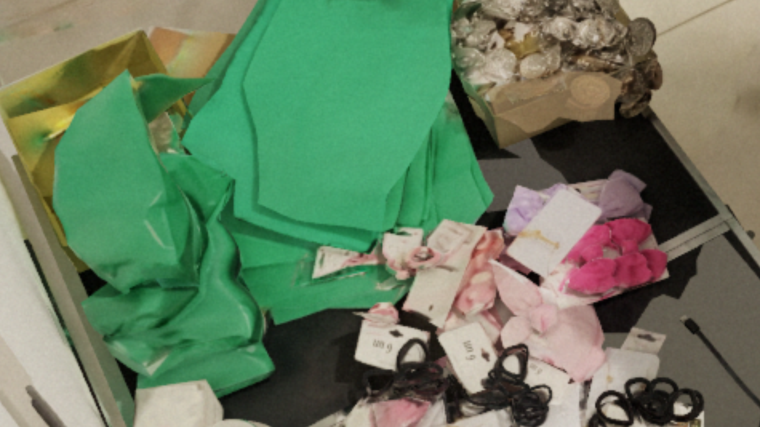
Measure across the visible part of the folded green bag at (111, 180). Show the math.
Actual size ≈ 12.3 cm
Opposite edges: (54, 176), (177, 185)
Size in pixels = sqrt((177 - 54)^2 + (185 - 176)^2) = 123 px
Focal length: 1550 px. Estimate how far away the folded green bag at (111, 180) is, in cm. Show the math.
Depth = focal length * actual size / size in pixels = 1550 * 12.3 / 123 = 155.0 cm
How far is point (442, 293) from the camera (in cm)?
146.5
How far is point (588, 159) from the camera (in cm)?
159.3
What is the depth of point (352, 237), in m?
1.514
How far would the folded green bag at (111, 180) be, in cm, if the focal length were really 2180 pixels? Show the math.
Depth = focal length * actual size / size in pixels = 2180 * 12.3 / 123 = 218.0 cm
